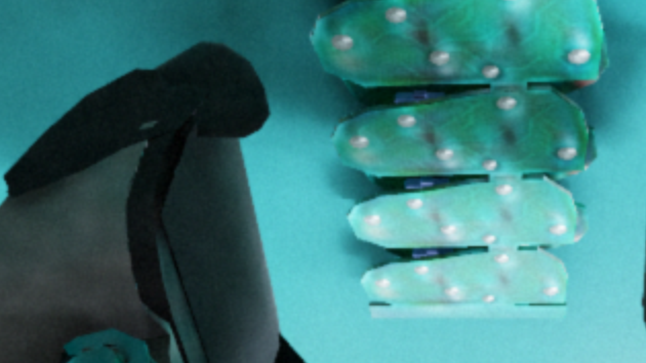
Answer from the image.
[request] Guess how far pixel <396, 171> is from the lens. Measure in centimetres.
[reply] Somewhere near 13.6 centimetres.
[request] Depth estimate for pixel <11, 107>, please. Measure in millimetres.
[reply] 148 millimetres.
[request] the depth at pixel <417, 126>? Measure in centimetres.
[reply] Roughly 12.6 centimetres.
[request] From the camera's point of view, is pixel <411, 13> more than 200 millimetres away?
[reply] no
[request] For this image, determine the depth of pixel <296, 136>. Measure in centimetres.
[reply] The depth is 14.6 centimetres.
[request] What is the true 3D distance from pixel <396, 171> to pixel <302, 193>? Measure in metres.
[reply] Best guess: 0.028 metres.
